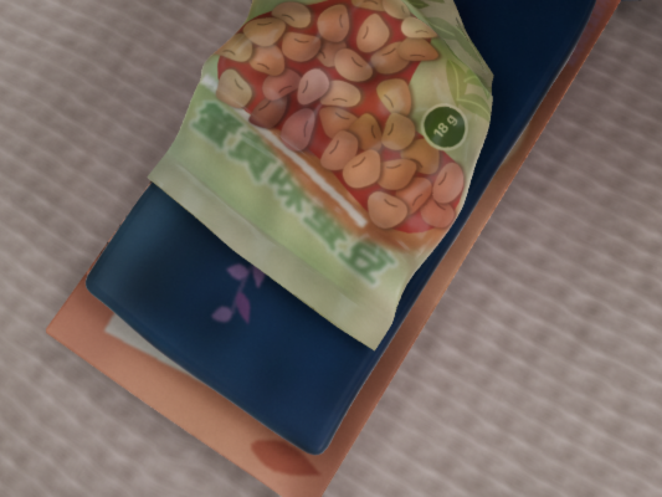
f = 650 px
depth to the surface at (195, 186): 179mm.
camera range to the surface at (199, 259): 179mm.
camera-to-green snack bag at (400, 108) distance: 165mm.
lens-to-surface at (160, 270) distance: 178mm.
